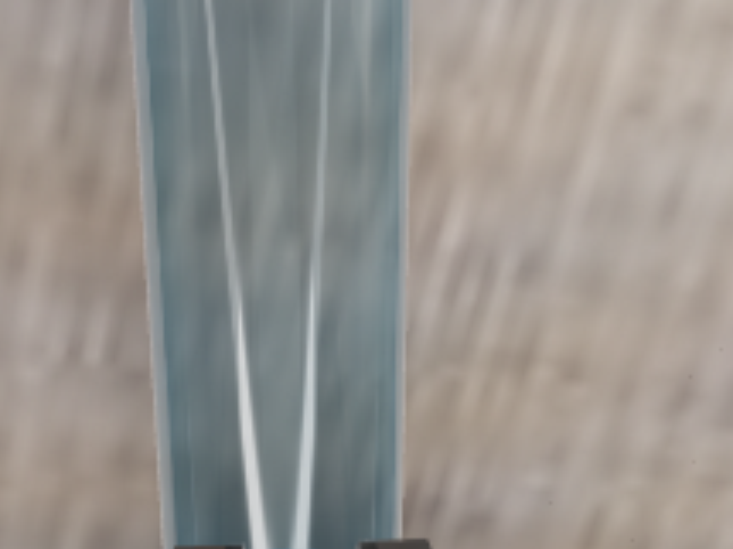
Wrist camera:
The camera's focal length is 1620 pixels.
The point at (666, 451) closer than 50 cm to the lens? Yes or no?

Yes.

